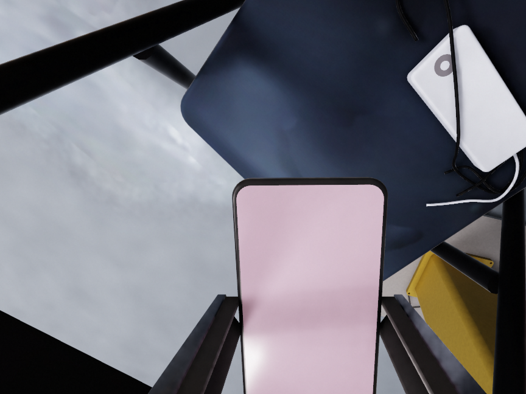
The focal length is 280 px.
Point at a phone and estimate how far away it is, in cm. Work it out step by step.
Location: (298, 299)
Endpoints: (238, 311), (381, 310)
Size in pixels = sqrt((381 - 238)^2 + (311 - 310)^2) = 143 px
Physical size: about 7.3 cm
Distance = focal length * physical size / size in pixels = 280 * 7.3 / 143 = 14.3 cm
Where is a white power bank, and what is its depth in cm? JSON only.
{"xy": [482, 140], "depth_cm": 32.2}
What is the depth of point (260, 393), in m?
0.156
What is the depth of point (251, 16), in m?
0.325
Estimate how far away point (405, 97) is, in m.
0.339
